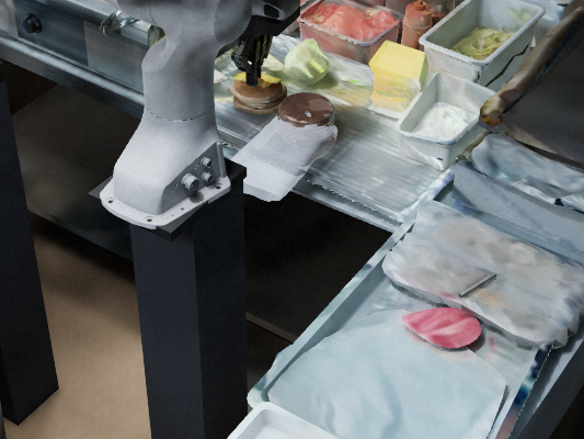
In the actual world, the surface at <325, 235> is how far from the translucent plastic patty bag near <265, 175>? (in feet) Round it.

3ft

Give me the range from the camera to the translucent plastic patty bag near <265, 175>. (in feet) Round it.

7ft

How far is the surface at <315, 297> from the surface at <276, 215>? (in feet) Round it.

1ft

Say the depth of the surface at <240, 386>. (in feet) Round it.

7ft

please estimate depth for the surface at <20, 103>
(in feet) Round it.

11ft

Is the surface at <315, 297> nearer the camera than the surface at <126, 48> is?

No

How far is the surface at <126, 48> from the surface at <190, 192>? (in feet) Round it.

2ft

